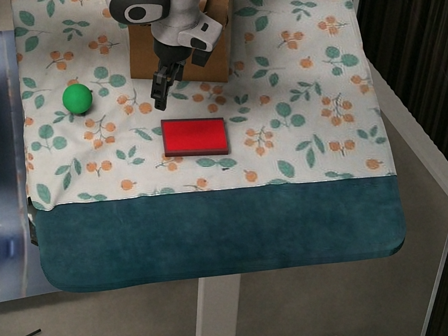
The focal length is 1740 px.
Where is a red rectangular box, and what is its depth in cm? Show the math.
Pixel: (190, 136)
Opposite edges: (162, 138), (226, 136)
Apparent size = √((226 - 162)² + (138 - 136)²) = 64 px
Real size ≈ 12.8 cm
Depth = focal length × real size / apparent size = 1740 × 12.8 / 64 = 348.0 cm
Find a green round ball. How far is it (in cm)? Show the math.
Pixel: (75, 96)
Opposite edges: (66, 109), (87, 88)
Apparent size = √((87 - 66)² + (109 - 88)²) = 30 px
Real size ≈ 5.9 cm
Depth = focal length × real size / apparent size = 1740 × 5.9 / 30 = 342.2 cm
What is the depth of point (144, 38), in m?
3.468
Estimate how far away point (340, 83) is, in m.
3.588
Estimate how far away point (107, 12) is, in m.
3.666
